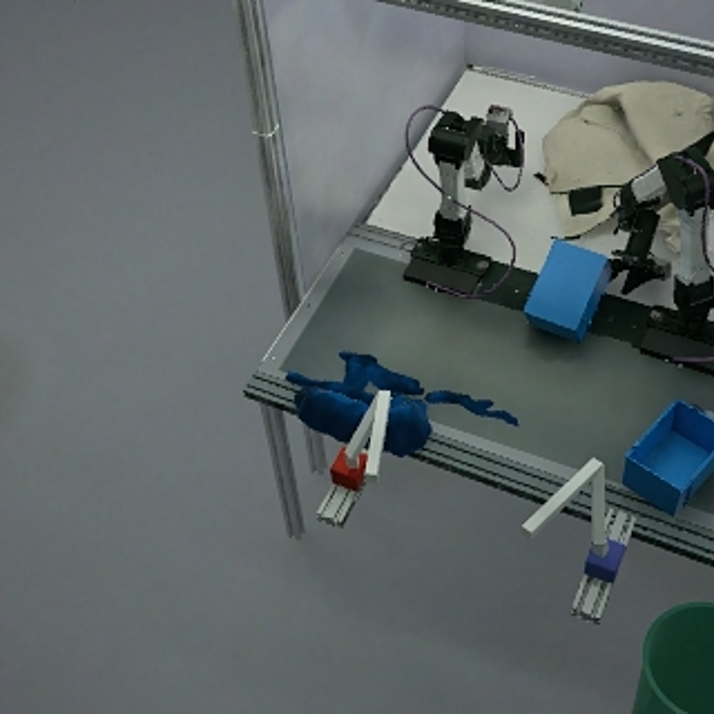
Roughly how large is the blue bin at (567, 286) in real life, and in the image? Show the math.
True size: about 20.7 cm
Edges: (550, 332), (585, 249)
Size in the image = sqrt((585 - 550)^2 + (332 - 249)^2) = 90 px
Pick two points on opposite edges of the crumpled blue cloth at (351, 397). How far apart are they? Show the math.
True size: about 35.5 cm
Edges: (285, 381), (428, 416)
Size in the image = sqrt((428 - 285)^2 + (416 - 381)^2) = 147 px
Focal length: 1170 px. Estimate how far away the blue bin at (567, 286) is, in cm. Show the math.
Depth = focal length * true size / size in the image = 1170 * 20.7 / 90 = 269.1 cm
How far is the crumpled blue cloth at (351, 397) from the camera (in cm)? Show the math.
Depth = focal length * true size / size in the image = 1170 * 35.5 / 147 = 282.6 cm
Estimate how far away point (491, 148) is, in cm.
292.5
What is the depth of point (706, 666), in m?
2.559
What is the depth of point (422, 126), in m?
3.355
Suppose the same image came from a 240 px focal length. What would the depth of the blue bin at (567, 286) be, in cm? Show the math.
Depth = focal length * true size / size in the image = 240 * 20.7 / 90 = 55.2 cm
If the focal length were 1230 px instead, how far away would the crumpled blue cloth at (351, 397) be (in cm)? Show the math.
Depth = focal length * true size / size in the image = 1230 * 35.5 / 147 = 297.0 cm
